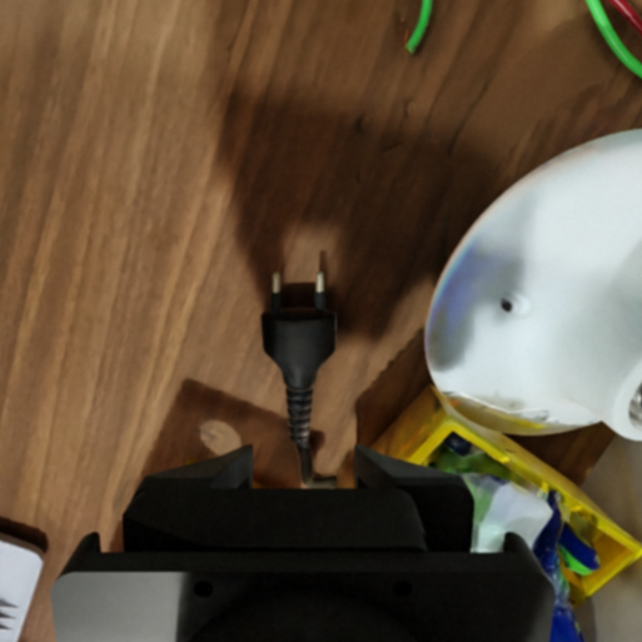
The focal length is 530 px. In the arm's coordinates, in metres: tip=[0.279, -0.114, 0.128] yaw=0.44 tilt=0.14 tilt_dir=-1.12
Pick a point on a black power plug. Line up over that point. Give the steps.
Black power plug: at (289, 333)
Spot straight below the gripper: (303, 414)
Error right in the picture ≈ -0.006 m
Error up in the picture ≈ 0.041 m
Picture right, in the arm's axes = (cos(yaw), sin(yaw)) = (cos(0.44), sin(0.44)) = (0.905, 0.426)
Picture up, in the arm's axes = (-sin(yaw), cos(yaw)) = (-0.426, 0.905)
Move = error right * picture right + error up * picture up = -0.006 * (0.905, 0.426) + 0.041 * (-0.426, 0.905) = (-0.023, 0.035) m
Goal = tip + move = (0.279, -0.114) + (-0.023, 0.035) = (0.256, -0.079) m
Length of the move = sqrt((-0.023)^2 + 0.035^2) = 0.042 m
Lined up already (within 0.02 m)? 0.042 >= 0.02, so no
